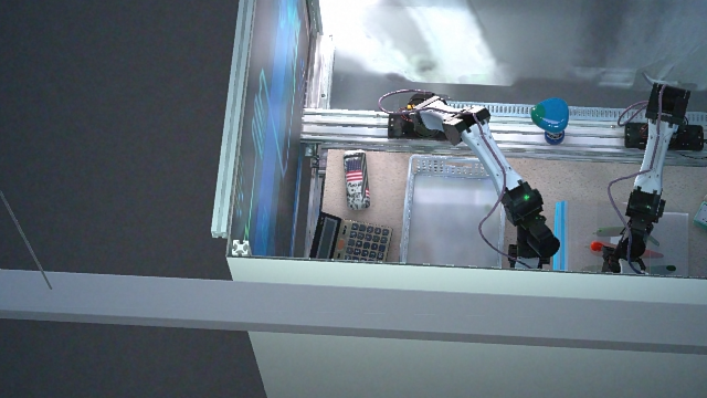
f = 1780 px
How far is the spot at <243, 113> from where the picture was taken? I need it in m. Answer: roughly 3.64 m
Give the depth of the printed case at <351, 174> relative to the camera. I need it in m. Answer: roughly 4.55 m
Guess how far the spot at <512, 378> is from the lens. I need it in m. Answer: roughly 3.97 m
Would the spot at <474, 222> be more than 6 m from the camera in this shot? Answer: no
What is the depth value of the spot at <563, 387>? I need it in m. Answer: roughly 3.99 m
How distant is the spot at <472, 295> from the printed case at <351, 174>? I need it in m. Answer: roughly 1.83 m
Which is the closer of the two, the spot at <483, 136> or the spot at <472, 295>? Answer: the spot at <472, 295>
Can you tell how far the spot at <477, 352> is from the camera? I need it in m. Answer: roughly 3.83 m
